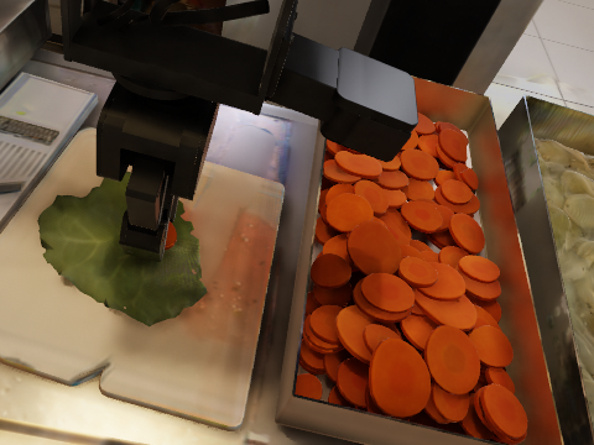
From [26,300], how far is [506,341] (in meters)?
0.334

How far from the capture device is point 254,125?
49.9 centimetres

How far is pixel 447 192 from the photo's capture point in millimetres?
481

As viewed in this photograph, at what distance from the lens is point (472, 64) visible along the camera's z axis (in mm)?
1666

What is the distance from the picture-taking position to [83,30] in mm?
236

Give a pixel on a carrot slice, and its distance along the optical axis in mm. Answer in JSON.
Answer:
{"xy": [449, 315], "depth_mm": 369}

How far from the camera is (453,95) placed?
542 mm

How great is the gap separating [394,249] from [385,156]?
148 mm

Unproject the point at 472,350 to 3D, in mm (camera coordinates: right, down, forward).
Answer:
(118, 87, 354)

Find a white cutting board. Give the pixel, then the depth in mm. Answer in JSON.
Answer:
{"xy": [55, 341], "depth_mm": 312}

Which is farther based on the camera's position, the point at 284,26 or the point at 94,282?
the point at 94,282

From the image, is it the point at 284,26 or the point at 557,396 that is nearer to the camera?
the point at 284,26

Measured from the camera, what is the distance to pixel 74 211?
0.371 m

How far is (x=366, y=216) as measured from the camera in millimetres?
409

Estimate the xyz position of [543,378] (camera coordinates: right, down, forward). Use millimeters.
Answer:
(160, 102, 343)

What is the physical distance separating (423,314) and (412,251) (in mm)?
63

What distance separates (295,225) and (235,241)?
0.060m

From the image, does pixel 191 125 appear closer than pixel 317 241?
Yes

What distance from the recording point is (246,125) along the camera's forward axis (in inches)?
19.56
